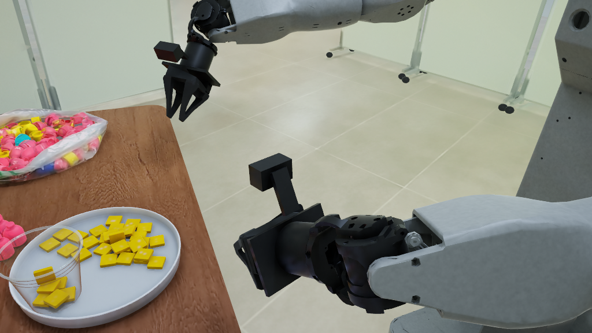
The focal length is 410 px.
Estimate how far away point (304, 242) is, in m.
0.401
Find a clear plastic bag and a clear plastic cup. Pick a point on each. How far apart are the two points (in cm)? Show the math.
Clear plastic bag: pixel (87, 142), depth: about 89.7 cm
Clear plastic cup: pixel (45, 252), depth: about 56.6 cm
Offset across the image: about 20.3 cm
Depth offset = 89.7 - 56.6 = 33.1 cm
Distance = sqrt(offset across the image^2 + depth offset^2) = sqrt(20.3^2 + 33.1^2) = 38.8 cm
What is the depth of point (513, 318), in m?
0.317
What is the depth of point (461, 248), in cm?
30.9
